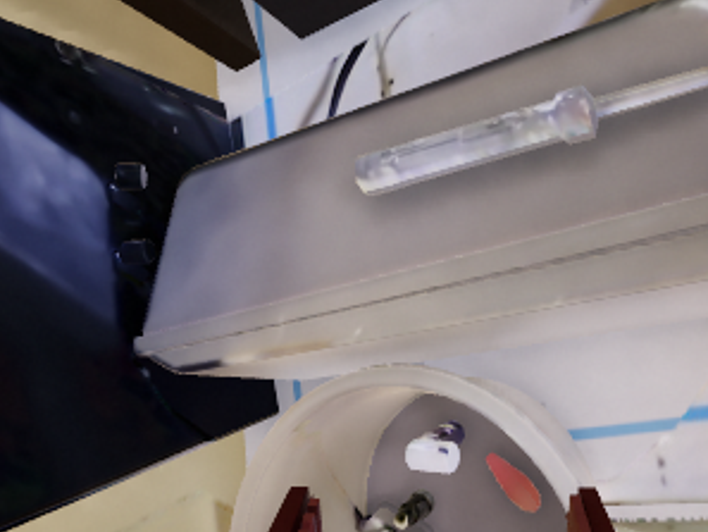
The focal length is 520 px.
Q1. Which is nearest the camera out of the dark rectangular panel @ (20,211) and the clear screwdriver @ (501,137)?
A1. The clear screwdriver is closer to the camera.

Q2. distance camera the surface at (342,192)
A2. Estimated at 21.0 centimetres.

Q3. How far is the surface at (435,468) from where the picture was taken?
A3. 22.0 centimetres from the camera.

Q4. How far off is the surface at (210,432) from whoever took this picture?
A4. Close to 28.1 centimetres.

Q5. Along the viewing direction, how far away is the surface at (408,151)?
A5. I'd say 17.5 centimetres.

